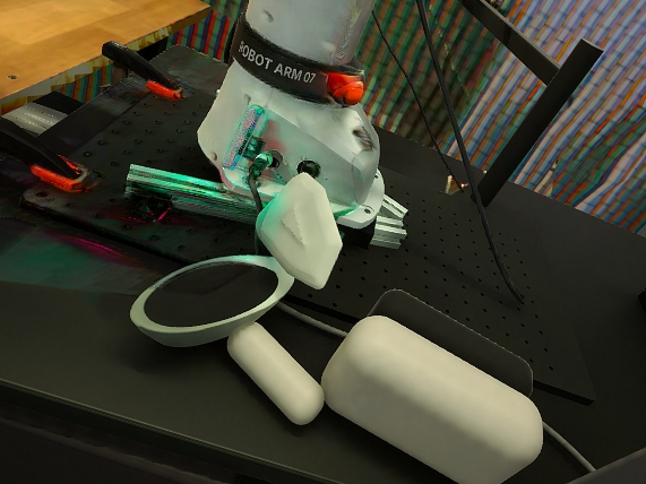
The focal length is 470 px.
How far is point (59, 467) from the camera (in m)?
0.344
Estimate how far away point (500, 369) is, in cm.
37.6
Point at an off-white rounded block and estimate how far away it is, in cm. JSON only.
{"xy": [387, 370], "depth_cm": 33.5}
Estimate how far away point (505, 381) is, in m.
0.374
